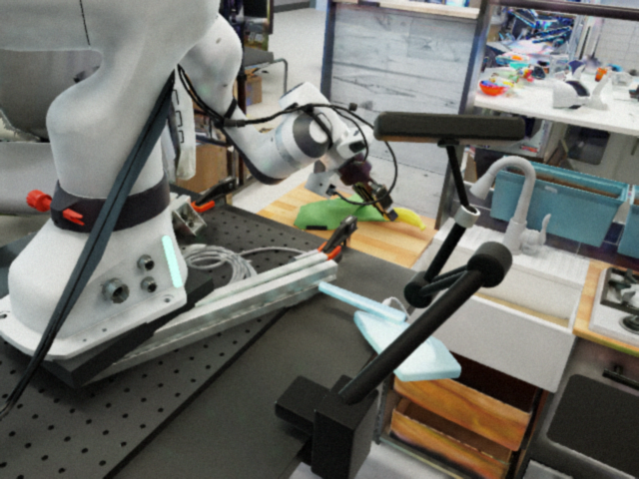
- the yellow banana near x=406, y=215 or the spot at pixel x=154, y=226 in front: the spot at pixel x=154, y=226
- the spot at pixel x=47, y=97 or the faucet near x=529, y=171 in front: the faucet near x=529, y=171
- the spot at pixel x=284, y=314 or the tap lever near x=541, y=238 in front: the spot at pixel x=284, y=314
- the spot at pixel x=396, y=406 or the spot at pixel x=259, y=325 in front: the spot at pixel x=259, y=325
